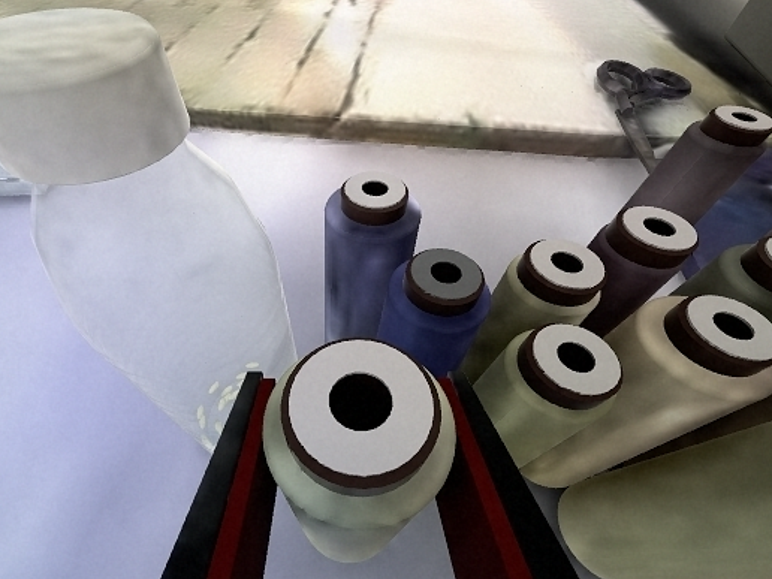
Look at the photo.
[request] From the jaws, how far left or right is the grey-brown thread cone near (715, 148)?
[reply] right by 179 mm
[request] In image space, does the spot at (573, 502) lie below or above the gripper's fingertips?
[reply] below
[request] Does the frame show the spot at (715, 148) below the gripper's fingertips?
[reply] no
